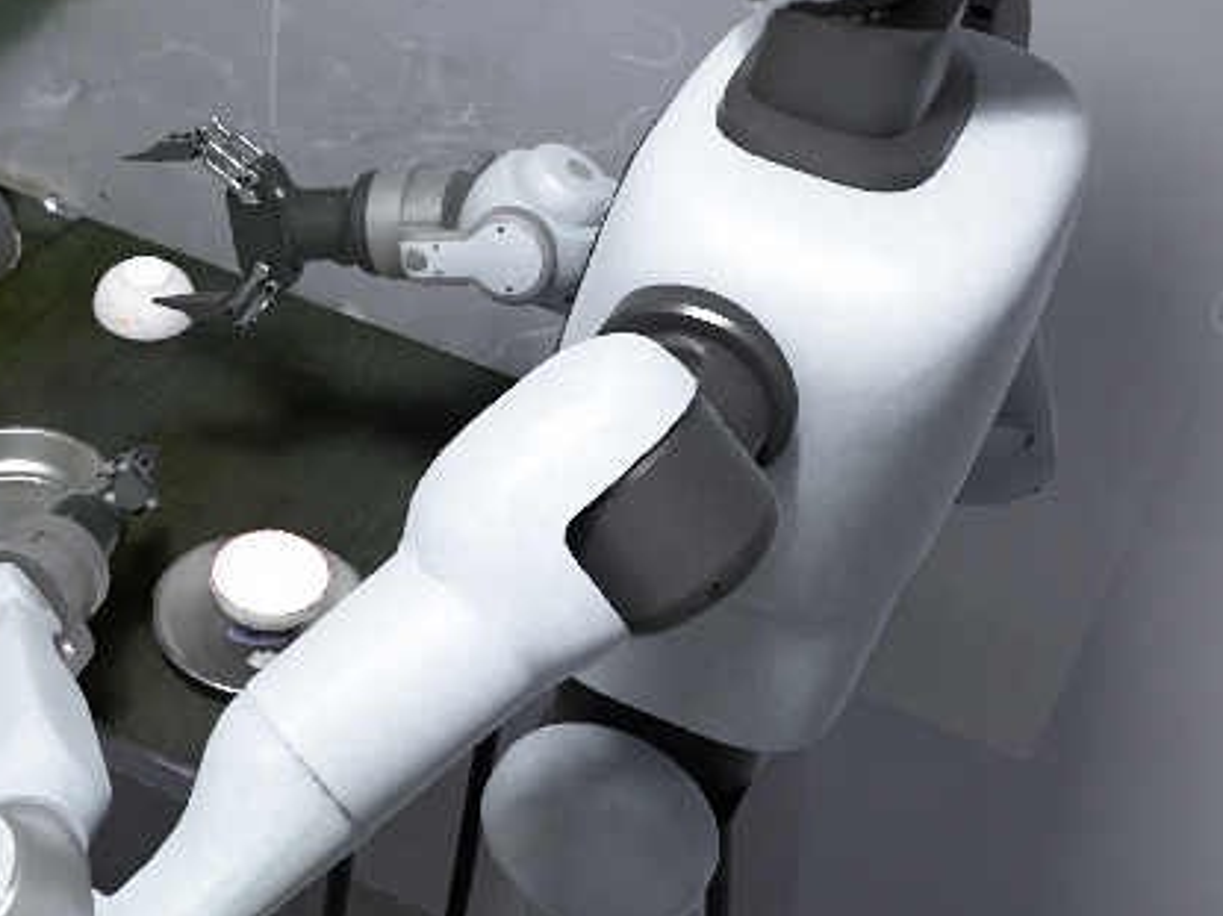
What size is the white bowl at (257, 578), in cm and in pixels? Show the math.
True size ≈ 8.5 cm
Edges: (212, 580), (330, 580)
Apparent size = 330 - 212 = 118 px
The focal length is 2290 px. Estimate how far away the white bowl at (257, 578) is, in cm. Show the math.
Distance from the camera = focal length × true size / apparent size = 2290 × 8.5 / 118 = 165.0 cm
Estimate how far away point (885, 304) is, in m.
1.030
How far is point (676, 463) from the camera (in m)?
0.986
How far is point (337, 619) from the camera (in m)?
1.014
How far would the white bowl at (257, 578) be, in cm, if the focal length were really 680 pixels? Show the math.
Distance from the camera = focal length × true size / apparent size = 680 × 8.5 / 118 = 49.0 cm
